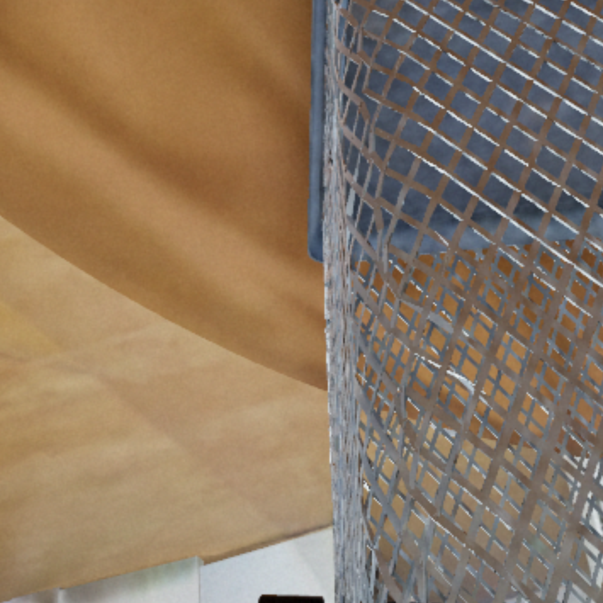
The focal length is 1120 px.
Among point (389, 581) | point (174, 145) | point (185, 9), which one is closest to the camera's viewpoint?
point (389, 581)

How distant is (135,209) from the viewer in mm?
183

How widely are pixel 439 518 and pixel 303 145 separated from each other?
10.7 cm

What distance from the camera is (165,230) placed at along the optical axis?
188 mm

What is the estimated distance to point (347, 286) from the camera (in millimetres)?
100

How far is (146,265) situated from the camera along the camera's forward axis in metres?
0.20

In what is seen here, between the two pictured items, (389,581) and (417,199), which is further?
(417,199)

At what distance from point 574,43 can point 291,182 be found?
5.0 centimetres

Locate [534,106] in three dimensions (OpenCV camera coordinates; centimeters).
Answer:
(2.0, -1.7, 9.9)

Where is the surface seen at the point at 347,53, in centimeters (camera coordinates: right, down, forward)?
(0.4, -2.4, 11.0)

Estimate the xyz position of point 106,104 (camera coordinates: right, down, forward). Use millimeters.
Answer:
(-28, -28, 164)

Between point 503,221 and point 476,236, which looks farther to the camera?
point 476,236

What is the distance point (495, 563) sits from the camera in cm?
7.0

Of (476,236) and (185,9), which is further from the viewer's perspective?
(476,236)

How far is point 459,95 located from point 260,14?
30 mm

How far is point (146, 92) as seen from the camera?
0.16 m

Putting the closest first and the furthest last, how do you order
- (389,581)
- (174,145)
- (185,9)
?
(389,581)
(185,9)
(174,145)

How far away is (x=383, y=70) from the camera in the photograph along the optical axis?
10.4 cm

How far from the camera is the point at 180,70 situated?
16.0cm

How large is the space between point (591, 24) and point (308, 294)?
0.10 meters

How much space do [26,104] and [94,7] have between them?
0.067ft

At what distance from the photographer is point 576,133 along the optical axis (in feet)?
0.32

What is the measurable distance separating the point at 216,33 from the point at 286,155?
0.03m
